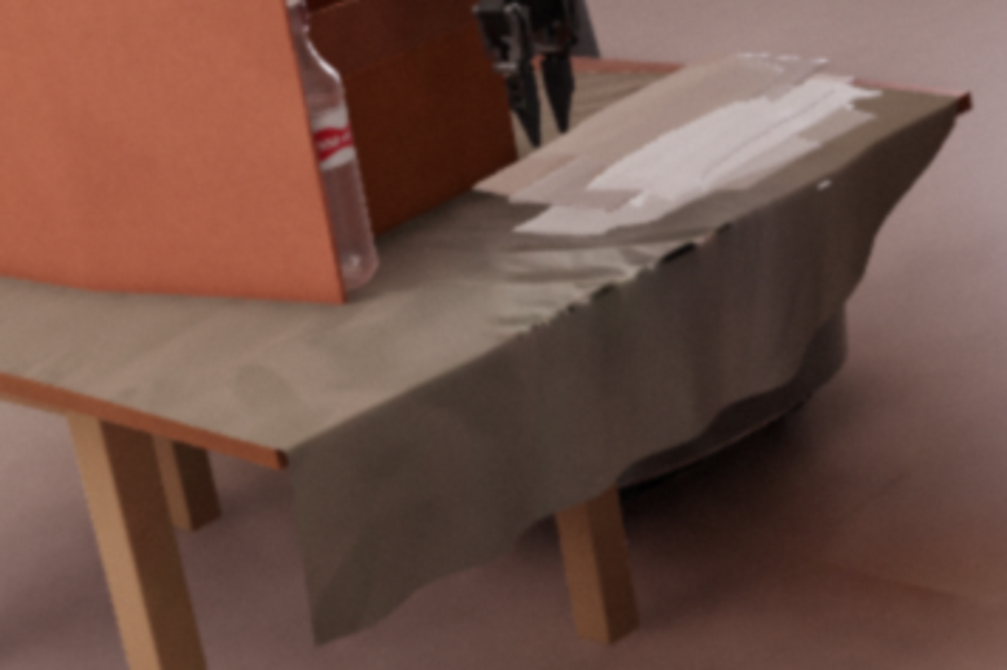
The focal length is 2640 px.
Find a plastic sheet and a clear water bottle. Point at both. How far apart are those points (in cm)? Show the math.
Plastic sheet: at (697, 100), depth ~ 225.1 cm
Clear water bottle: at (349, 202), depth ~ 197.2 cm
Difference in the image plane ~ 29.0 cm
Depth difference = 225.1 - 197.2 = 27.9 cm
Total distance = sqrt(difference in the image plane**2 + depth difference**2) = sqrt(29.0**2 + 27.9**2) = 40.2 cm
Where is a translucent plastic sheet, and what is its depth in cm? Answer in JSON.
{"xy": [572, 190], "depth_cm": 209.8}
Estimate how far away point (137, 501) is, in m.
2.057
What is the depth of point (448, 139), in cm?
215.0
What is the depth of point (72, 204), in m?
2.065
